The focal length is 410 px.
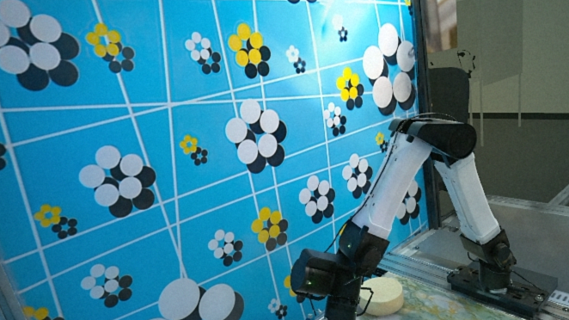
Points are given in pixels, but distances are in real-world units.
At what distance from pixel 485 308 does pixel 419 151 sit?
401 mm

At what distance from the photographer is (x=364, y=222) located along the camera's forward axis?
26.97 inches

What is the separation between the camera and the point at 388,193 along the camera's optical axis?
68.1cm

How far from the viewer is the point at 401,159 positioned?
0.674m

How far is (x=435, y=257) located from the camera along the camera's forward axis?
40.58 inches

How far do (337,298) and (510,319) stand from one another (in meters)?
0.370

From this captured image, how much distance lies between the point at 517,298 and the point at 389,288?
26.2cm

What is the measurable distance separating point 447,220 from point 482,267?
17.52 inches

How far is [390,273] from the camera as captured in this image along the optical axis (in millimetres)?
1004

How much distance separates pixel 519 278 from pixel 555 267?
0.128m

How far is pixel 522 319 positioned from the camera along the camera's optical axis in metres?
0.749

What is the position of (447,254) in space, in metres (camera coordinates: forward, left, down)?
(1.036, -0.440, 0.252)

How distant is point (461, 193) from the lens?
0.728 metres

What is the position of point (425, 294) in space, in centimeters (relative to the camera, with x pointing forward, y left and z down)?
(89.0, -32.7, 31.0)

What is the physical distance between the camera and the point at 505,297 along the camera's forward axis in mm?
782

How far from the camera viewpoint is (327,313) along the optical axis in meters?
0.689

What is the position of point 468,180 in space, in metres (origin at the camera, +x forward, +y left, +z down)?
(0.721, -0.343, 0.038)
